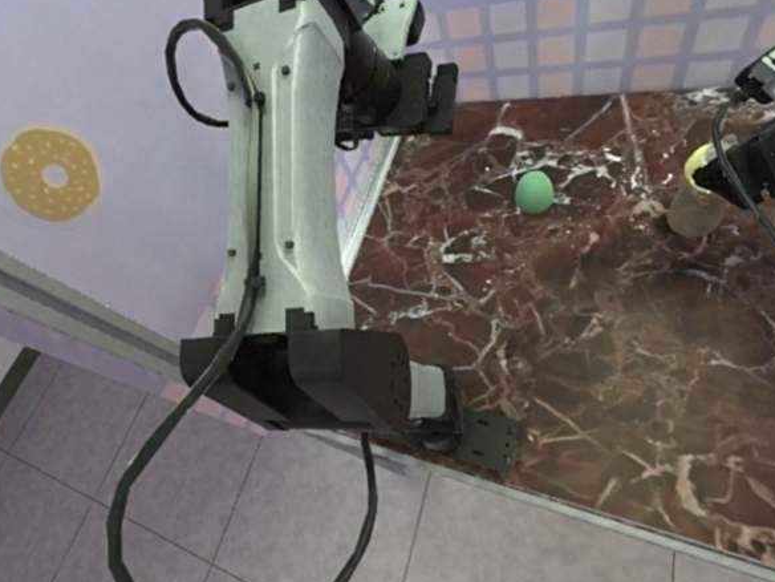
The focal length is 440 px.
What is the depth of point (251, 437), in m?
1.548
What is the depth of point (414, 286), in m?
0.740
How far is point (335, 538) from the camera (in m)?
1.299
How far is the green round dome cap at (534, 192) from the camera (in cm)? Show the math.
True size ≈ 6.6 cm
Opposite edges: (534, 171), (534, 212)
Size in pixels = 212 − 171 = 41 px
Depth = focal length × true size / size in pixels = 440 × 6.6 / 41 = 70.8 cm
